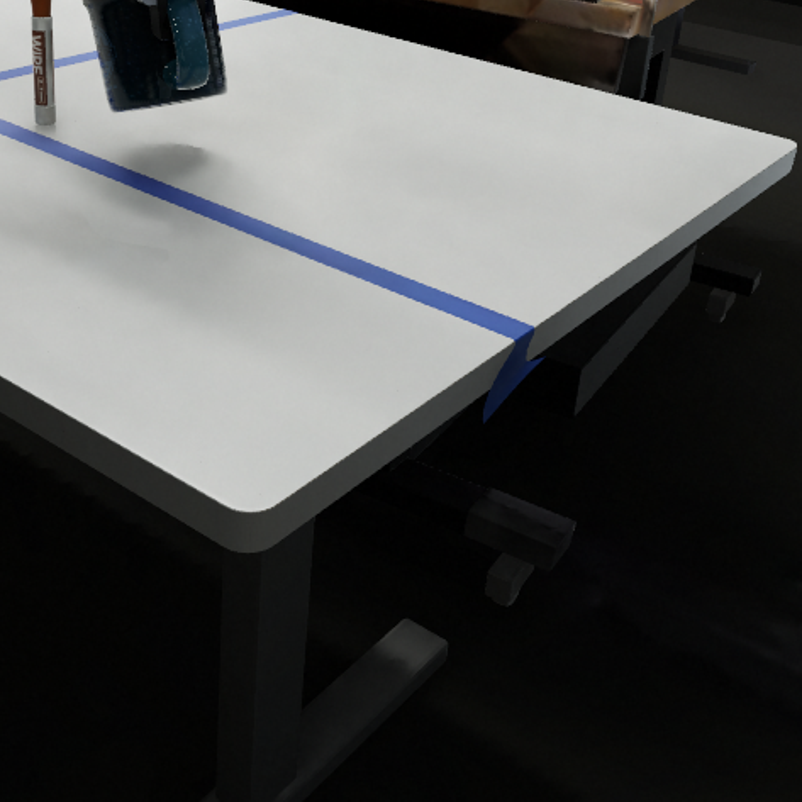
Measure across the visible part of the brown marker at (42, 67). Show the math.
True span ≈ 9.2 cm
Edges: (41, 17), (45, 125)
Span in the image = √((45 − 41)² + (125 − 17)²) = 108 px
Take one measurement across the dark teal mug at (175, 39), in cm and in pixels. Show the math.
True span ≈ 9.7 cm
Edges: (96, 53), (220, 32)
Span in the image = √((220 − 96)² + (53 − 32)²) = 126 px
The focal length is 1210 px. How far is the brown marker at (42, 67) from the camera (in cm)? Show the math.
Depth = focal length × true span ÷ span in the image = 1210 × 9.2 ÷ 108 = 103.1 cm
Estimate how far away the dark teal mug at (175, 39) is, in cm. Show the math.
Depth = focal length × true span ÷ span in the image = 1210 × 9.7 ÷ 126 = 93.2 cm
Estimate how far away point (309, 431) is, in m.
0.625
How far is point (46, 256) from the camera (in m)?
0.793
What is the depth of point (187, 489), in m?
0.579
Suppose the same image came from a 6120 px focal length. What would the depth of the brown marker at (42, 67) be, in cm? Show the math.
Depth = focal length × true span ÷ span in the image = 6120 × 9.2 ÷ 108 = 521.3 cm
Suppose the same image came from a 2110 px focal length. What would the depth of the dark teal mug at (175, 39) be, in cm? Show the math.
Depth = focal length × true span ÷ span in the image = 2110 × 9.7 ÷ 126 = 162.4 cm
